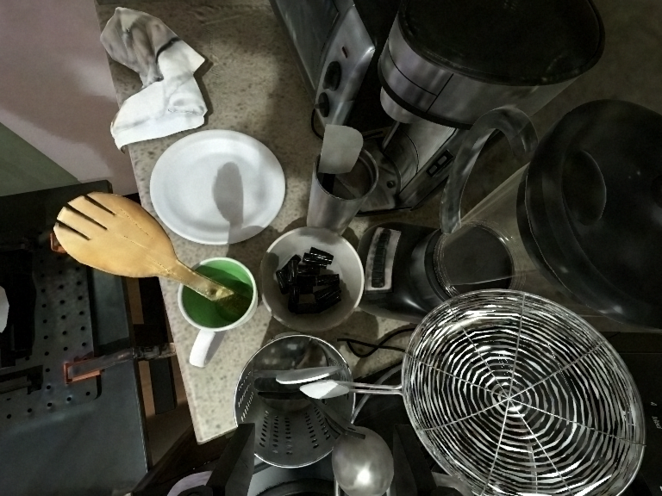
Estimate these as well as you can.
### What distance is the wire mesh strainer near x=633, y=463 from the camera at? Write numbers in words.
one hundred seventy-three millimetres

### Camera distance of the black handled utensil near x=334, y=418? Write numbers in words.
two hundred forty-six millimetres

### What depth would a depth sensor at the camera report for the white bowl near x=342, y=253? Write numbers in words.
four hundred sixty-one millimetres

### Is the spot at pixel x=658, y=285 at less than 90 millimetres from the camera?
no

